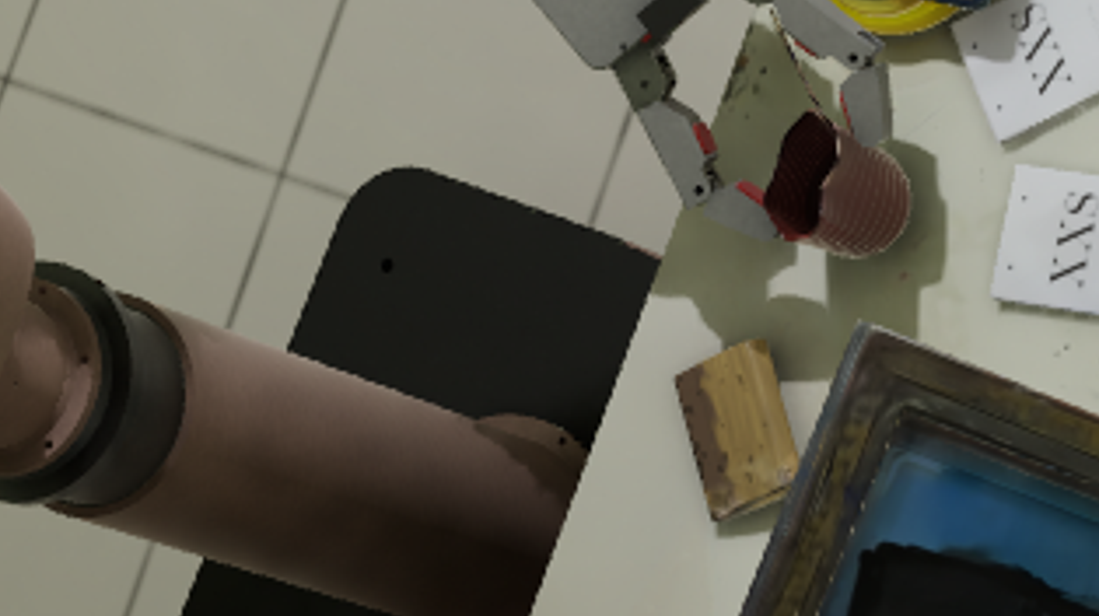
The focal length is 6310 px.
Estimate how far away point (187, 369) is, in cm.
427.4
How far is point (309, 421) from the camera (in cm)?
440.1
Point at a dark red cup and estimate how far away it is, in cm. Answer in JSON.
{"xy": [845, 197], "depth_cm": 407.1}
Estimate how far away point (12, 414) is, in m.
4.14
